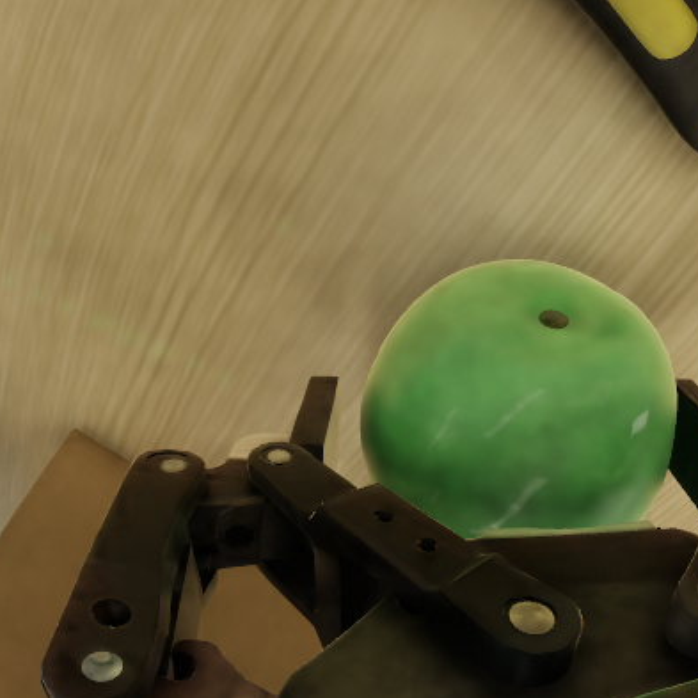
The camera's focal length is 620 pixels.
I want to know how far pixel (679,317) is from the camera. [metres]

approximately 0.170 metres

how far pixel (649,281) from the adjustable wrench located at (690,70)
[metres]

approximately 0.067 metres

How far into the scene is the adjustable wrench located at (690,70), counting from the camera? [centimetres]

approximately 11.4 centimetres

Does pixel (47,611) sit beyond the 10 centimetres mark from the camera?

yep

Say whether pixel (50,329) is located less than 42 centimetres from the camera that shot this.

yep

